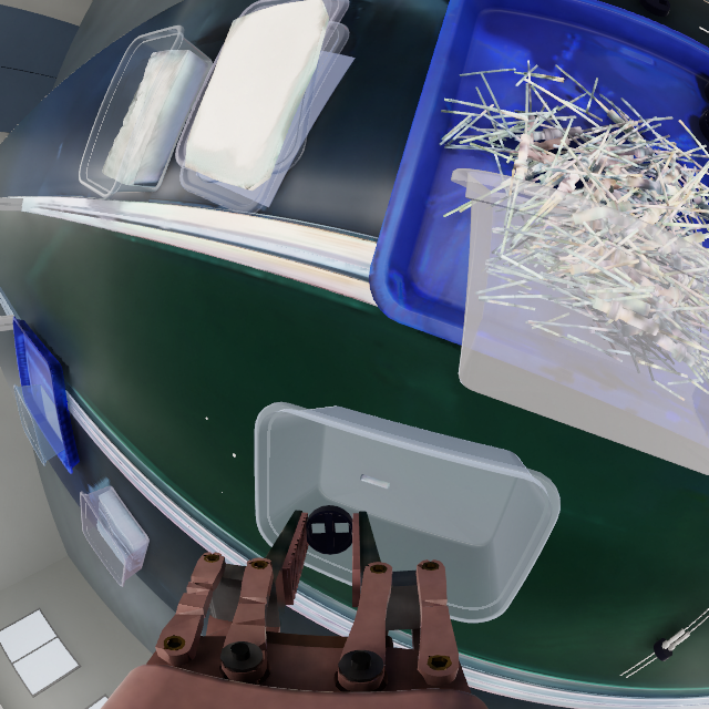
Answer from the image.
the surface at (105, 461) to the black end cap near (317, 542) dist (cm) ... 51
nearest pick (the clear tub near (632, 370), the black end cap near (317, 542)) ... clear tub
the surface at (105, 461) depth estimate (cm) ... 47
range the clear tub near (632, 370) to the surface at (318, 334) (cm) ... 21
farther from camera (the surface at (511, 143) vs the surface at (252, 359)) ... surface at (252, 359)
the surface at (511, 697) range from camera (cm) ... 22
